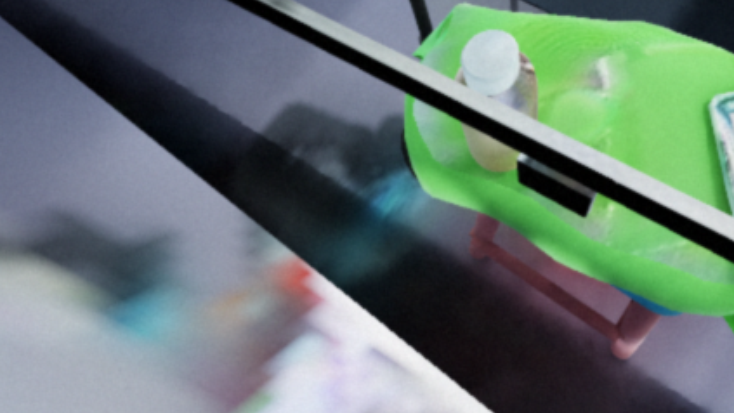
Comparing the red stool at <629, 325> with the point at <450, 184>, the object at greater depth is the red stool at <629, 325>.
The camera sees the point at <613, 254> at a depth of 51.7 cm.
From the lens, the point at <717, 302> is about 48.4 cm away.
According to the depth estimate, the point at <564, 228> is 53.9 cm from the camera.
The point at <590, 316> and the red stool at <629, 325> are 9.6 cm apart.
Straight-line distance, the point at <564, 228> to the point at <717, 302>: 16.2 cm.
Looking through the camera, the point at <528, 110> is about 43.6 cm away.
